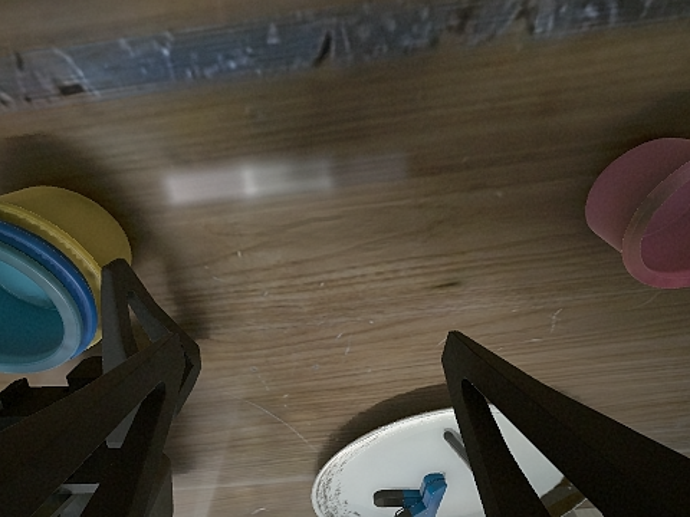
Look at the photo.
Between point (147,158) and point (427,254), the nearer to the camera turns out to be point (147,158).
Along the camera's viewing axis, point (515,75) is 15 cm out.
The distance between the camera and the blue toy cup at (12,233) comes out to 11 cm.
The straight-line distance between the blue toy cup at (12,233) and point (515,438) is 37 cm.
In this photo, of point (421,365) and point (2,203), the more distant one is point (421,365).
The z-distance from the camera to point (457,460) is 31 cm.
